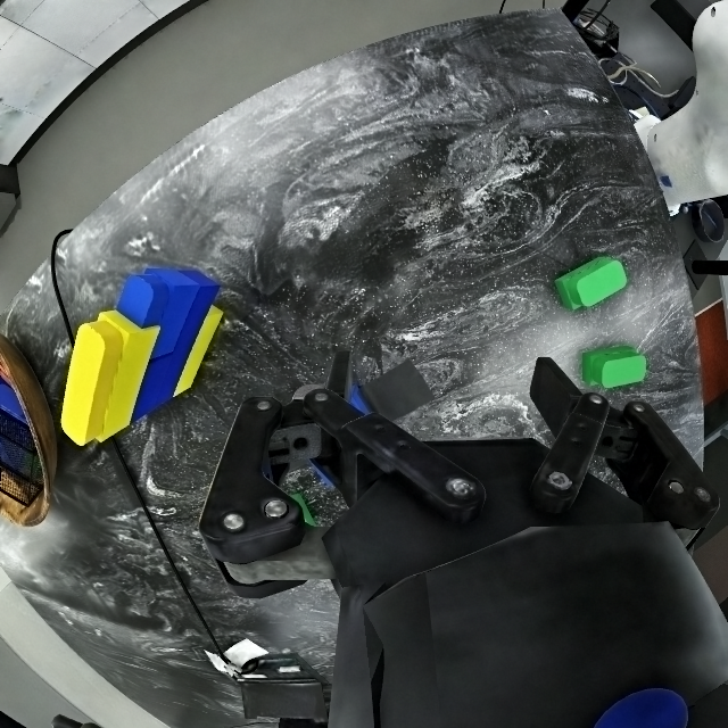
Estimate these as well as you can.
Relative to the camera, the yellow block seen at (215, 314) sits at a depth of 12.9 inches.
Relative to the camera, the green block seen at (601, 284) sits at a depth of 11.0 inches.
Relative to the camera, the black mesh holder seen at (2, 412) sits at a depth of 13.3 inches.
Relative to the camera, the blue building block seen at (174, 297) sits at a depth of 9.2 inches.
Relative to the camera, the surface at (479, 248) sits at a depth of 12.5 inches.
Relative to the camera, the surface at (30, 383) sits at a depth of 13.2 inches.
